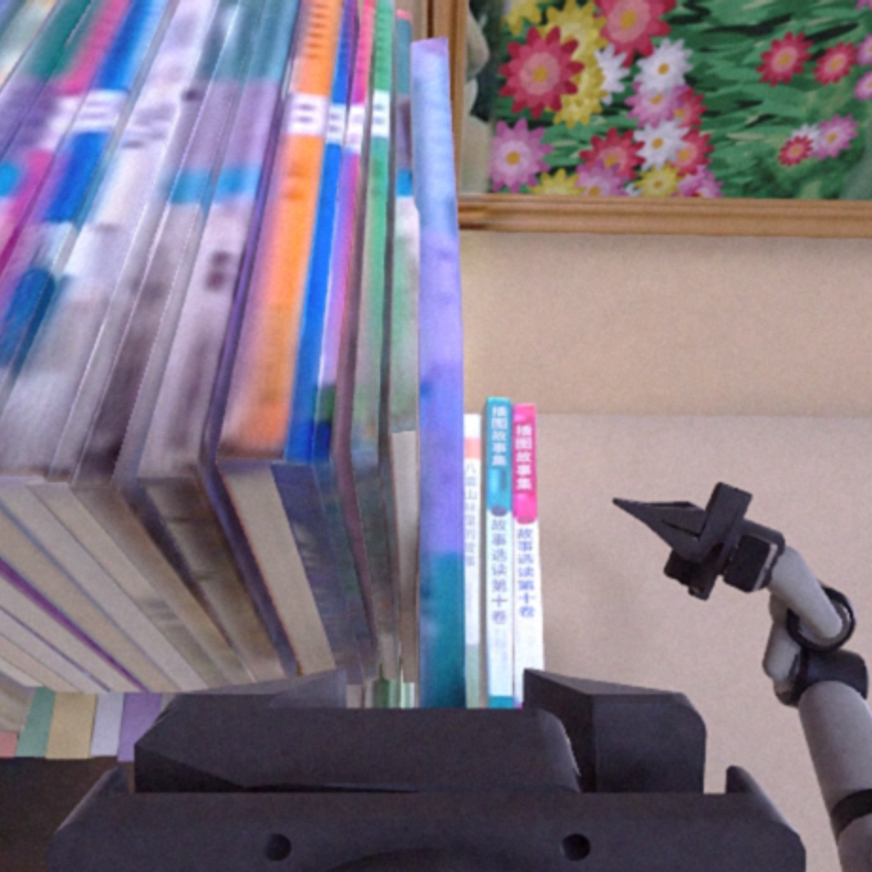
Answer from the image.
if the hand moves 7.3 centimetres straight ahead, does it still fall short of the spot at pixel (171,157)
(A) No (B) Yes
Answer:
A
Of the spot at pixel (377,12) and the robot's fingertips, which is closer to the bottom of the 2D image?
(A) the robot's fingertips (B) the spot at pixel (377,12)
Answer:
A
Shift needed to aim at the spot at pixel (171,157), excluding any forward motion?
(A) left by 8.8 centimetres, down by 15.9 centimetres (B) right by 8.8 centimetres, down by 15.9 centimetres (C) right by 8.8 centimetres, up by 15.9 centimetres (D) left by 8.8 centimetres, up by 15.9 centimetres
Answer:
D
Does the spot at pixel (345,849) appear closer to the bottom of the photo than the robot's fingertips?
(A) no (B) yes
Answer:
B
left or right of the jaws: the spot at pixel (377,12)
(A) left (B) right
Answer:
A
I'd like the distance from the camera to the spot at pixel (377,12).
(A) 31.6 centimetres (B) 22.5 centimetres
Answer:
A
